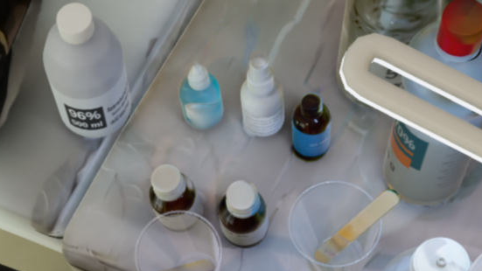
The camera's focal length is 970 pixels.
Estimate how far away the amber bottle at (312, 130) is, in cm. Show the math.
Physical size ≈ 3.4 cm
Edge pixels: (292, 130), (330, 130)
Size in the image = 330 − 292 = 38 px
Distance from the camera = focal length × physical size ÷ size in the image = 970 × 3.4 ÷ 38 = 86.8 cm
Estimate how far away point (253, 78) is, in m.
0.846
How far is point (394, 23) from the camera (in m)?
0.791
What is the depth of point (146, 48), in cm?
98.3
